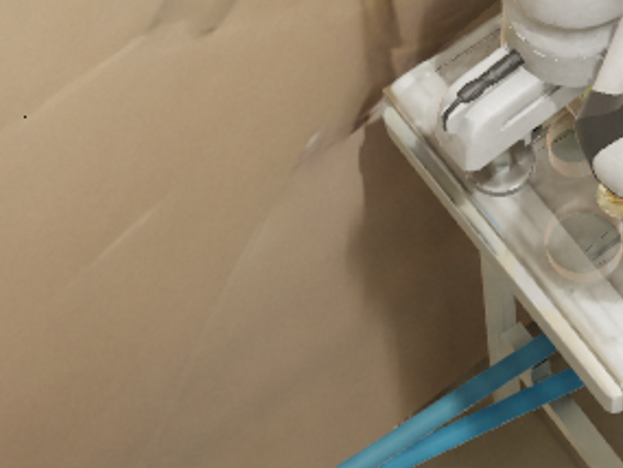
[request] Where along the depth axis is the spot at pixel (219,160), counting from the camera? [m] Tell me briefly.
[reply] Around 1.99 m.
[request] The spot at pixel (132,270) closer than 4 m to the lens? (yes/no)
[reply] Yes
[request] Tell me the distance from the camera to the spot at pixel (525,455). [m] Tell me briefly.
[reply] 2.63 m from the camera.
[request] how far apart the spot at pixel (337,431) and the spot at pixel (370,176)
[m] Tell me briefly.
[reply] About 0.45 m, straight-line.
[request] Could you tell me how far apart the spot at pixel (525,455) and the spot at pixel (547,97) really are? [m] Tell me briefly.
[reply] Approximately 0.91 m.
